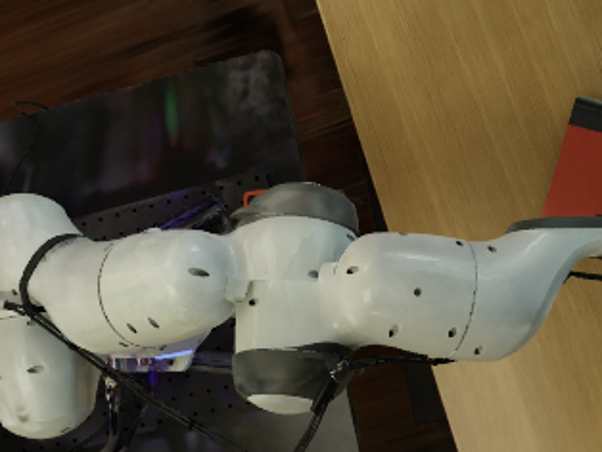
Query: Give the depth of the point at [340, 359] relative to the camera.
a. 178 cm
b. 79 cm
c. 52 cm
d. 118 cm
Result: d. 118 cm
Query: I'd like the distance from the camera to the point at [422, 261].
a. 192 cm
b. 71 cm
c. 117 cm
Result: c. 117 cm
Query: i need the depth for the point at [359, 43]
a. 129 cm
b. 254 cm
c. 181 cm
Result: c. 181 cm
